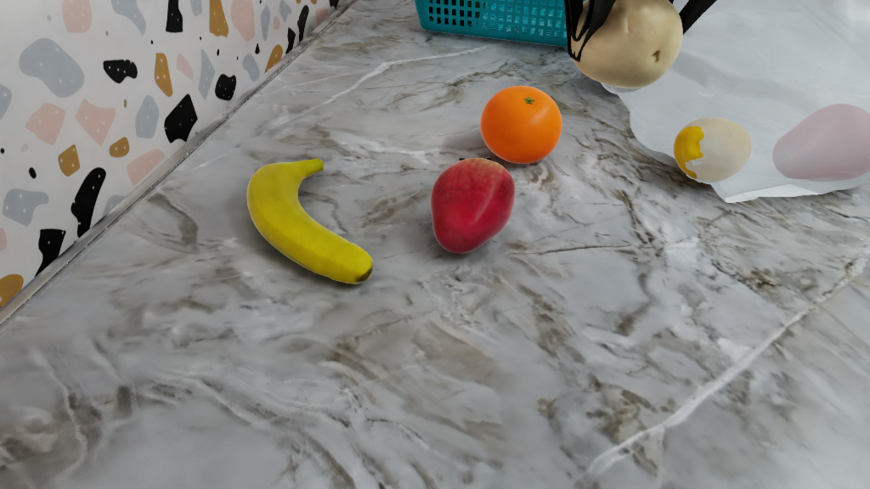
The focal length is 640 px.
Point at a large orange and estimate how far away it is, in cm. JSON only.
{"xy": [527, 131], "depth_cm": 53.9}
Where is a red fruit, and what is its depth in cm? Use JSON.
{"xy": [458, 219], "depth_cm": 42.9}
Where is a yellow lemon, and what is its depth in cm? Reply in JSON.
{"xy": [681, 144], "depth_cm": 52.7}
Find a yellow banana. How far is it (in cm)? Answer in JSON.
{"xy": [325, 260], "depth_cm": 40.7}
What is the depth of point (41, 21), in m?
0.427
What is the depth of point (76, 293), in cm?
40.1
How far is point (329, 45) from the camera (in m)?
0.818
